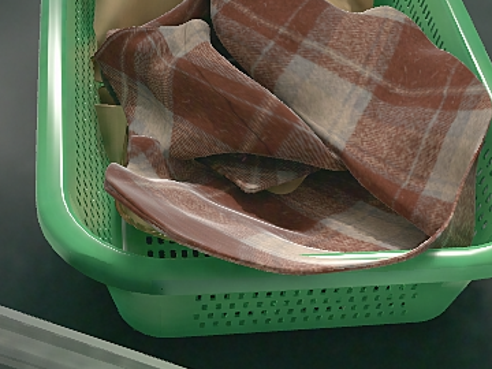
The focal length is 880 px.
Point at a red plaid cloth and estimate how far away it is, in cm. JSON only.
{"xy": [351, 93], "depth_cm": 54.9}
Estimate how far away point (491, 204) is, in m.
0.514
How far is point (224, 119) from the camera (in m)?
0.511
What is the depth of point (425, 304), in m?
0.503
